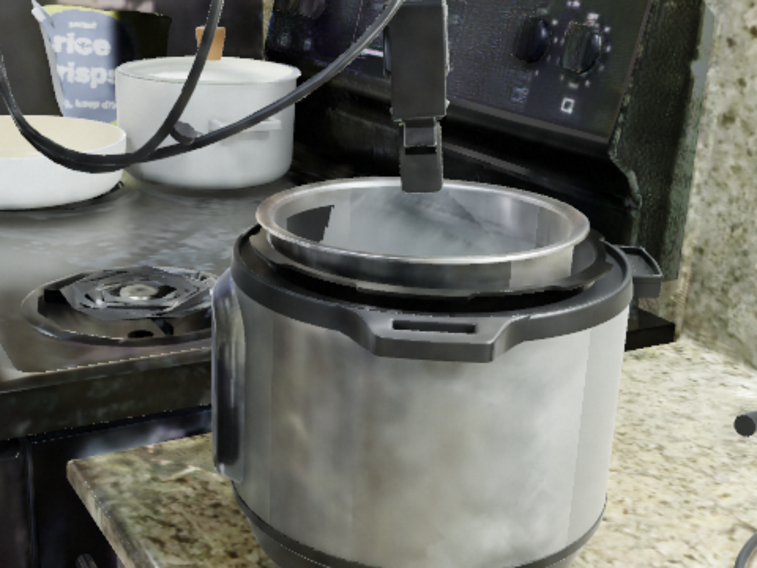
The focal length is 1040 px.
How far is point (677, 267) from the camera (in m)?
1.01
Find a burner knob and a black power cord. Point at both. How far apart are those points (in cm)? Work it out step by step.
Burner knob: pixel (533, 49), depth ~ 101.3 cm
Black power cord: pixel (749, 423), depth ~ 77.6 cm
Gap in the image plane ~ 35.1 cm
Depth gap = 101.3 - 77.6 = 23.7 cm
Total distance = sqrt(gap in the image plane**2 + depth gap**2) = sqrt(35.1**2 + 23.7**2) = 42.4 cm
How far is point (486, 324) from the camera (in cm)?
50.5
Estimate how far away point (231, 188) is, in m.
1.29
